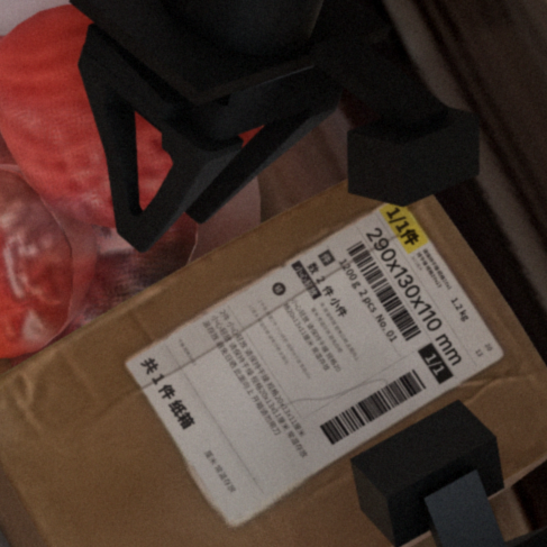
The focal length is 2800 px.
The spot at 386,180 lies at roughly 94 centimeters from the camera.
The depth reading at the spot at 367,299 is 108 centimeters.
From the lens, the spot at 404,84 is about 96 centimeters away.
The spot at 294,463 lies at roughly 106 centimeters from the camera.
